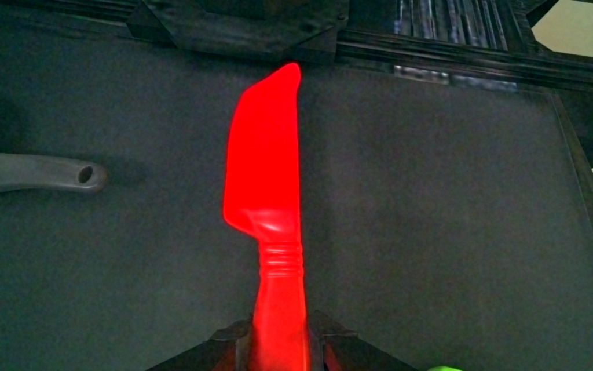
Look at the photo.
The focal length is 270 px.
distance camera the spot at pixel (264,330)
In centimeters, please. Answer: Approximately 10.8 centimetres.
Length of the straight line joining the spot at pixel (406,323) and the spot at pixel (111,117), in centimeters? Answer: Approximately 27.3 centimetres.
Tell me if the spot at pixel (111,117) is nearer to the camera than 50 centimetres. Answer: Yes.
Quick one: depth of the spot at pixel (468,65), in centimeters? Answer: Approximately 27.3 centimetres.
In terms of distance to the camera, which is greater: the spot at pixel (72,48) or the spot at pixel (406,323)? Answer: The spot at pixel (72,48).
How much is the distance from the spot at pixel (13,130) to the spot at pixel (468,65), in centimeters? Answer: Approximately 41.3 centimetres.
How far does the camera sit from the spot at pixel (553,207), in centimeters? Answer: Approximately 21.6 centimetres.
